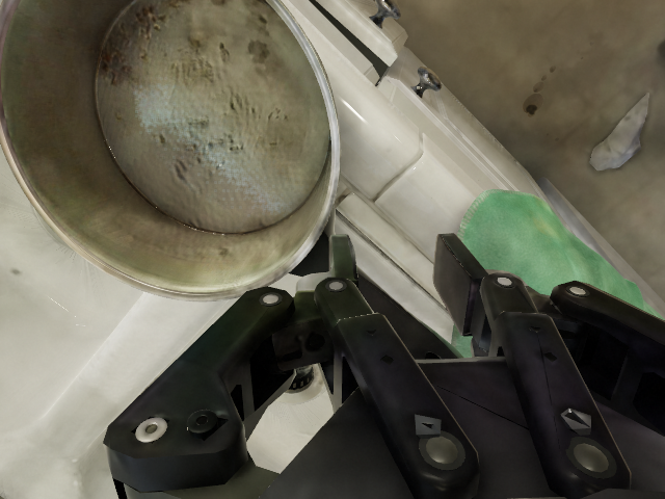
If you stretched a string from point (464, 313) straight to the crumpled tissue at pixel (627, 136), how long would it be?
about 113.3 cm
is the crumpled tissue at pixel (627, 136) more distant from the lens than point (315, 449)
Yes or no?
yes
Depth estimate for point (529, 382), please.
about 8.5 cm
From where this photo was taken, how far away is point (275, 56)?
about 22.3 cm
What's the length of the vector from point (490, 384) to point (159, 33)?
about 22.6 cm
